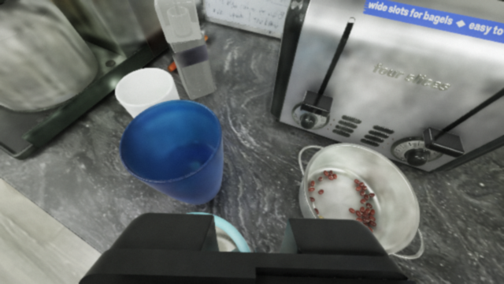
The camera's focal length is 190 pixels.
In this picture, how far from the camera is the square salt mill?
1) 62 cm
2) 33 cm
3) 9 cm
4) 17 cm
2) 33 cm

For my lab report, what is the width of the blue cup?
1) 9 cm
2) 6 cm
1) 9 cm

